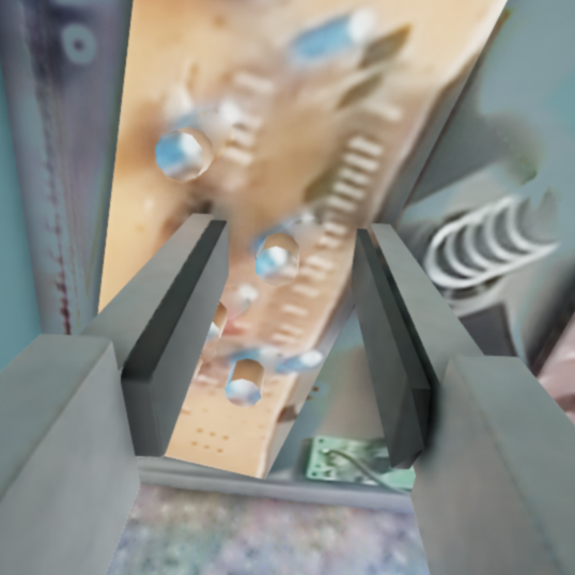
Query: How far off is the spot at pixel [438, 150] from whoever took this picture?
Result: I'd estimate 79 mm.
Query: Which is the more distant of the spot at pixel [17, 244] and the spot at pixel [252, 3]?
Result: The spot at pixel [17, 244] is the farther one.
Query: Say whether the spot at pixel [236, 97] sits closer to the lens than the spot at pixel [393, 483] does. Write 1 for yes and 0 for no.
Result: 1
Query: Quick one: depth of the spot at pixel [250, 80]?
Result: Looks like 71 mm.
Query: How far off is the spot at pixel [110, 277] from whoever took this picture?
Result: 93 mm or so.
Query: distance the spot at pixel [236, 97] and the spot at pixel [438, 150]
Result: About 41 mm.
